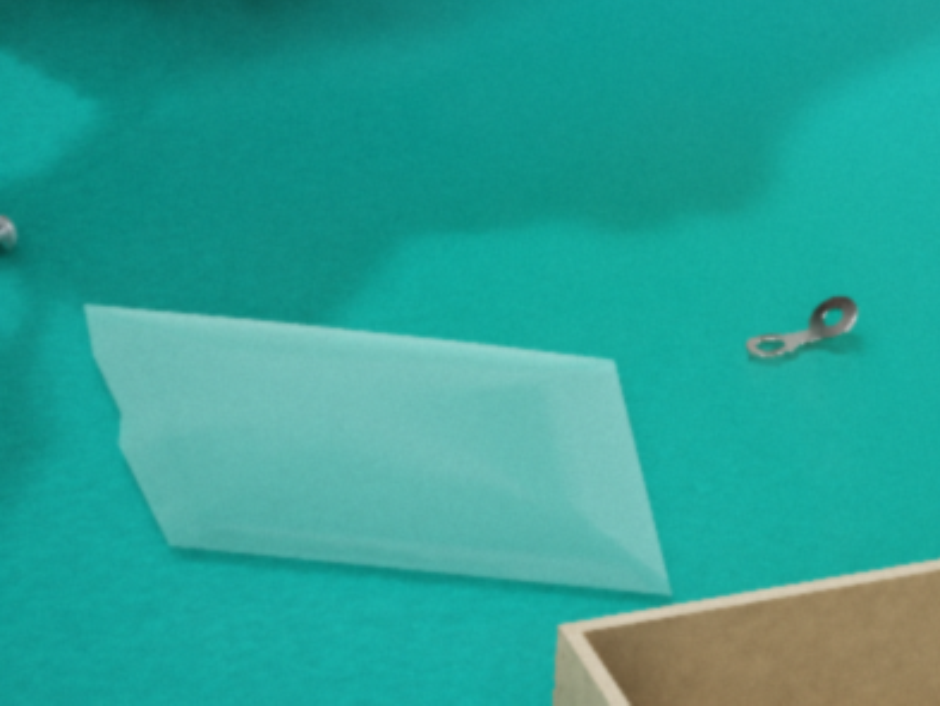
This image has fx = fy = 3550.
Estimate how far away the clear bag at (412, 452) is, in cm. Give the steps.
Real size ≈ 8.9 cm
Edges: (119, 423), (642, 475)
Size in pixels = sqrt((642 - 119)^2 + (475 - 423)^2) = 526 px
Depth = focal length * real size / size in pixels = 3550 * 8.9 / 526 = 60.1 cm
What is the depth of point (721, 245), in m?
0.683
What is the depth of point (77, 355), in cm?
62.6
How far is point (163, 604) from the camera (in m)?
0.560
